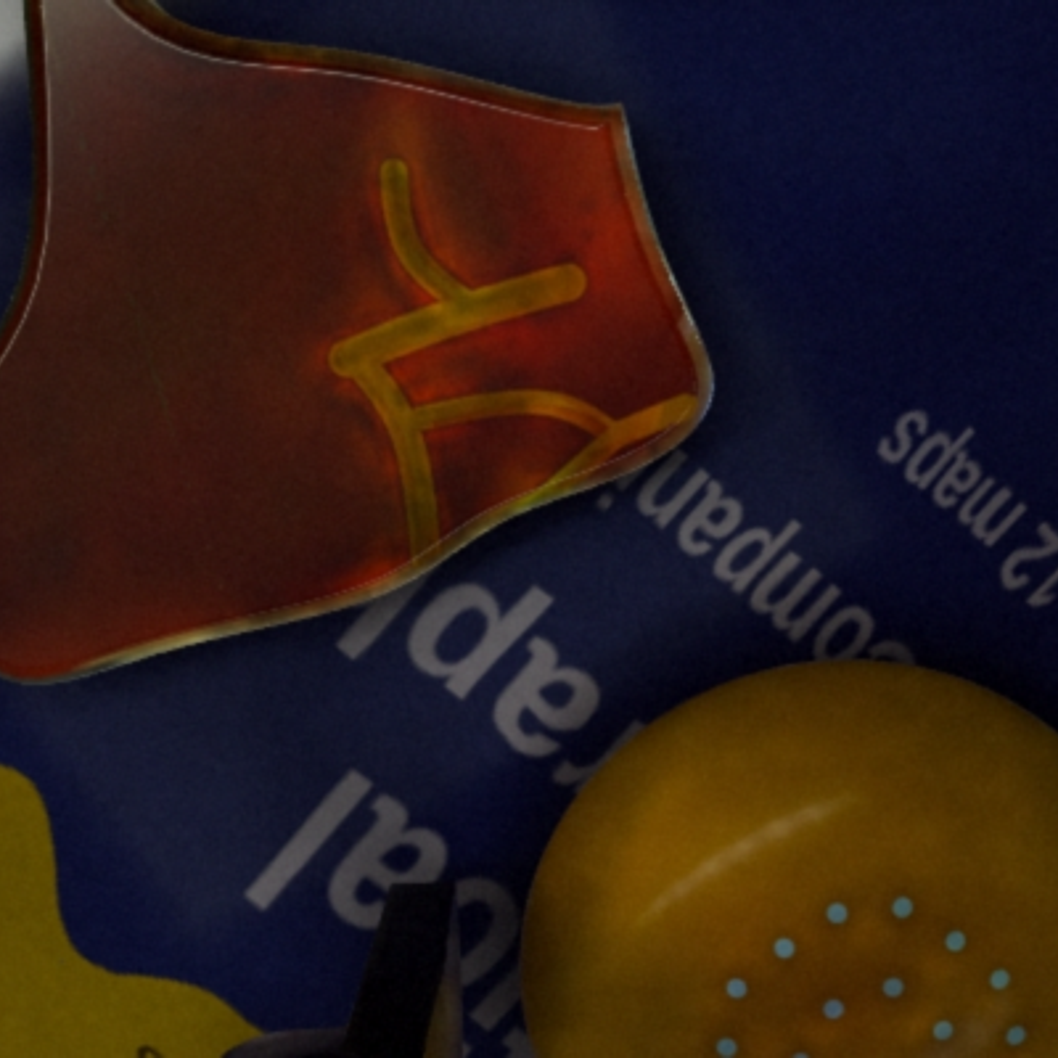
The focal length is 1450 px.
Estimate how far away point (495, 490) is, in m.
0.140
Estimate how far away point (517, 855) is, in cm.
16.1
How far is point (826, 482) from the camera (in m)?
0.153
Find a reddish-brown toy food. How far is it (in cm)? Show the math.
Pixel: (382, 265)
Edges: (286, 621), (395, 58)
Size in the image = √((395 - 286)² + (621 - 58)²) = 573 px
True size ≈ 5.4 cm
Depth = focal length · true size / size in the image = 1450 · 5.4 / 573 = 13.7 cm
